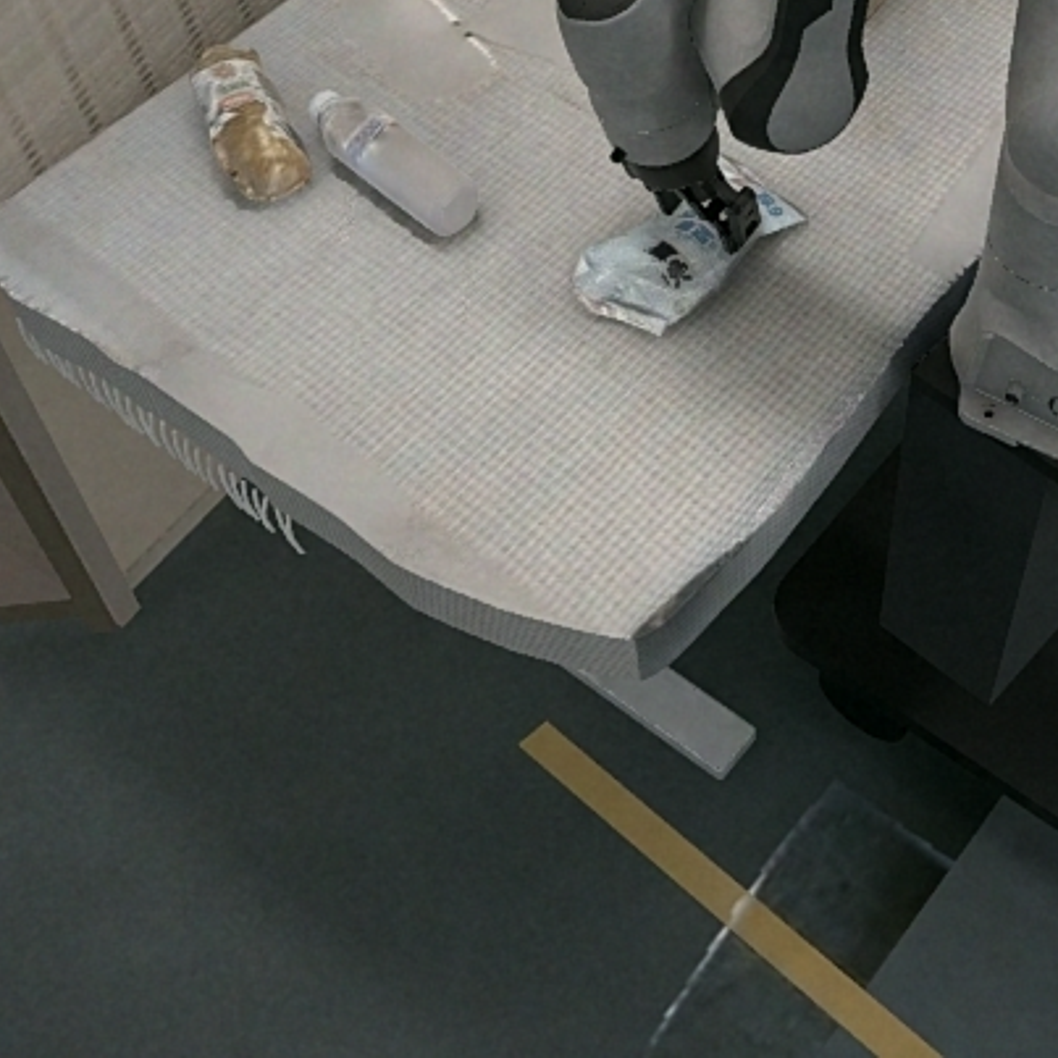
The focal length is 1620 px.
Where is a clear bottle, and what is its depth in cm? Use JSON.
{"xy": [413, 169], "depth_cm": 138.2}
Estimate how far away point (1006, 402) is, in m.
1.268
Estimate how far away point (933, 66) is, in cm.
152.3
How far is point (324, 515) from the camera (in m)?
1.268
